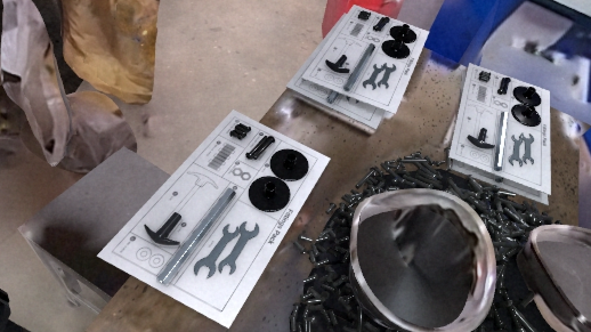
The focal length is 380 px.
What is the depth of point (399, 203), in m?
0.60
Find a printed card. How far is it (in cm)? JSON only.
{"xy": [353, 45], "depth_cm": 96.6}
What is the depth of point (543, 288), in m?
0.58
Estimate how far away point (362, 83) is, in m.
0.88
